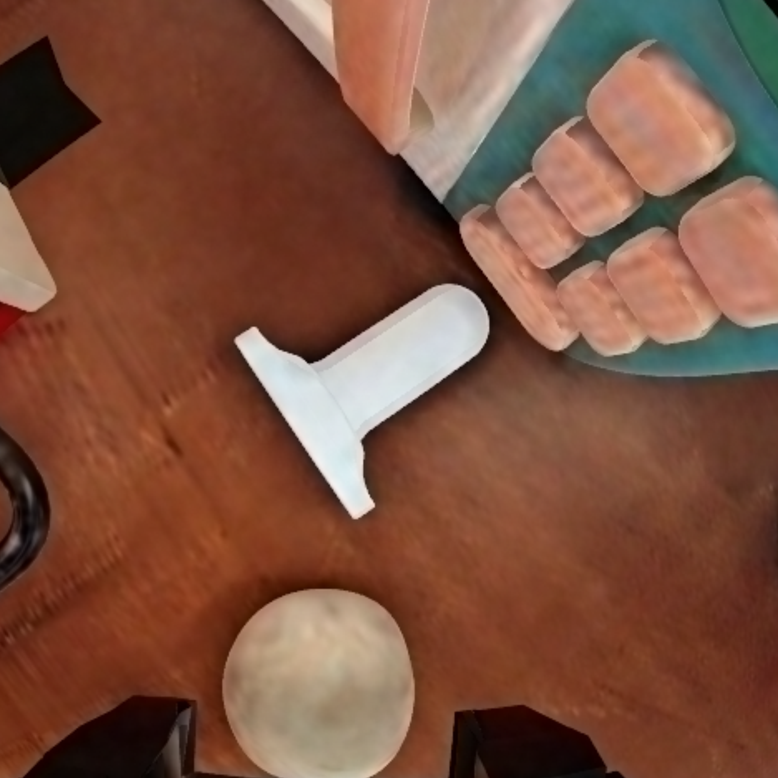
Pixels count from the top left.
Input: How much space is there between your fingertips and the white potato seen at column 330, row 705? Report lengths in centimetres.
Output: 1.0 cm
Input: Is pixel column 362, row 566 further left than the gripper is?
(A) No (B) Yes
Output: A
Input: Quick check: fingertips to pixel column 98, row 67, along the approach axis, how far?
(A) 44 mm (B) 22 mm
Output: A
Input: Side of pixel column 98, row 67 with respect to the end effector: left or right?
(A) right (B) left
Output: B
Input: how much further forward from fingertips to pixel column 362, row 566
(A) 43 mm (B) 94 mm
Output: A
